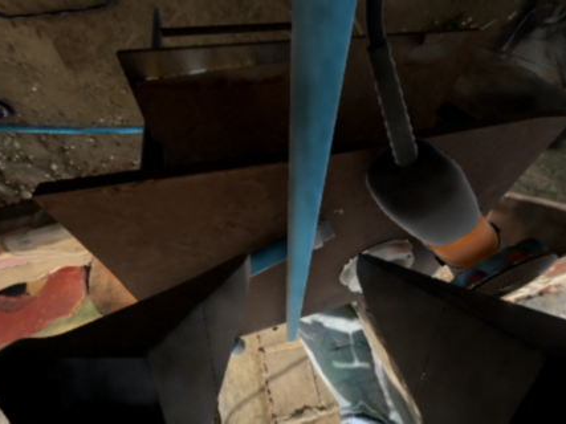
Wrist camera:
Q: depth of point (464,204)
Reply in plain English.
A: I'd estimate 183 mm.
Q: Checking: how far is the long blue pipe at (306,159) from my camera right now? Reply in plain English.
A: Roughly 119 mm.
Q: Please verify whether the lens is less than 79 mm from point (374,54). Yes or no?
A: no
